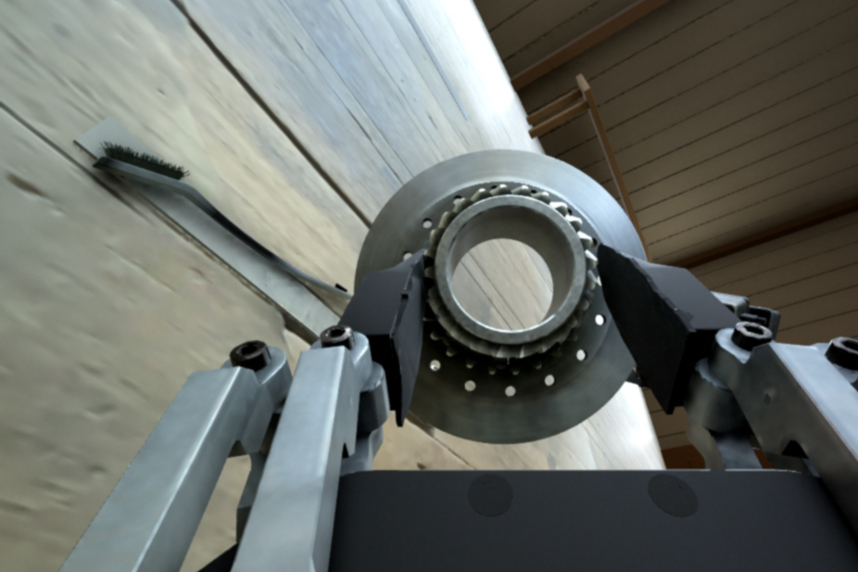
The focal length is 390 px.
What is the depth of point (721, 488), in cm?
4.3
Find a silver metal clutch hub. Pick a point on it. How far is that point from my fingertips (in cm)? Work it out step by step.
Where the fingertips would meet: pixel (511, 250), depth: about 13.1 cm
Silver metal clutch hub: pixel (454, 237), depth: about 10.5 cm
Ahead = object depth - fingertip depth = 10.5 - 13.1 = -2.6 cm
Right of the fingertips: about -1.7 cm
Down from the fingertips: about -0.1 cm
Total distance = sqrt(ahead^2 + right^2 + down^2) = sqrt((-2.6)^2 + (-1.7)^2 + (-0.1)^2) = 3.1 cm
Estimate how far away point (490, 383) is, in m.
0.136
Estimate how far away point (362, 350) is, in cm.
6.7
